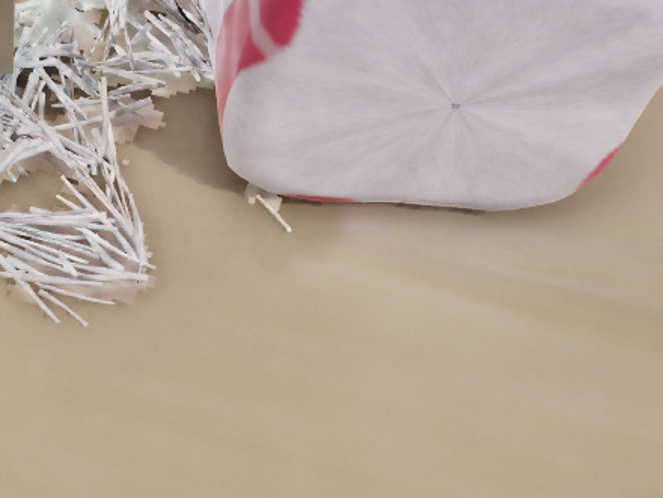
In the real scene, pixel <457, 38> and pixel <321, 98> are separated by 0.03 meters, point to point.
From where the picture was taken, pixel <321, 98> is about 0.26 meters away.
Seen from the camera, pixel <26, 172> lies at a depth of 0.28 meters.
